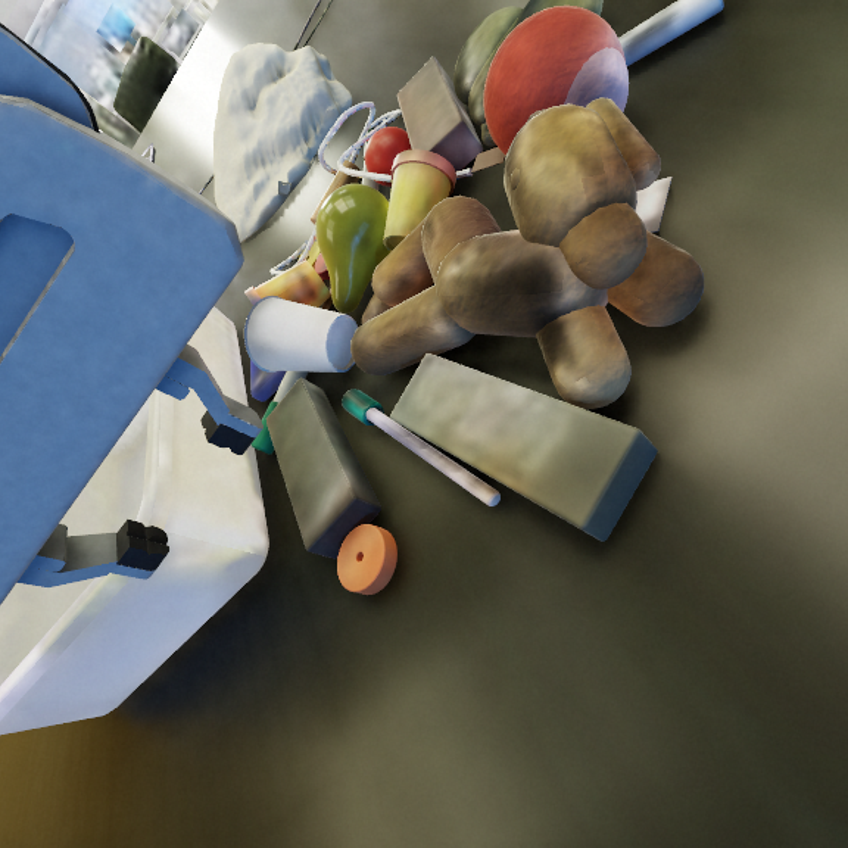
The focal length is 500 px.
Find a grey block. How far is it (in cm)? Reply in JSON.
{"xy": [574, 473], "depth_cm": 19.1}
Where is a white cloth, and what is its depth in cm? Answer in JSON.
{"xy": [261, 142], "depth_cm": 57.7}
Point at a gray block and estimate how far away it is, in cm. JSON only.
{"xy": [329, 468], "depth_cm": 29.6}
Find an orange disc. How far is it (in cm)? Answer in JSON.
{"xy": [367, 552], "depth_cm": 26.5}
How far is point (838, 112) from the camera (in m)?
0.201
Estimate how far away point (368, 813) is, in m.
0.218
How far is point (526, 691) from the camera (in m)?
0.194
